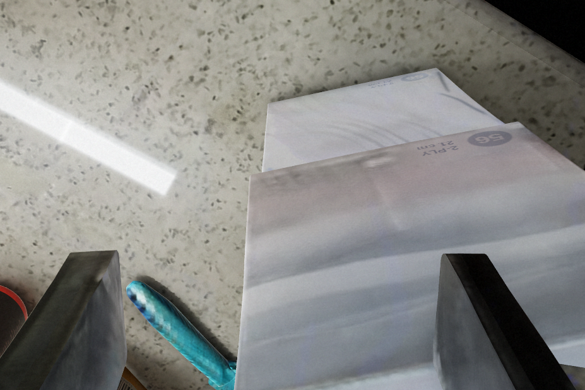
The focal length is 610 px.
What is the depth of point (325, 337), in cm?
14.0
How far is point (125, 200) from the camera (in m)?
0.392
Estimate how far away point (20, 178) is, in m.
0.386
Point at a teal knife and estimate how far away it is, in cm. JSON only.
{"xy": [153, 307], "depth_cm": 40.2}
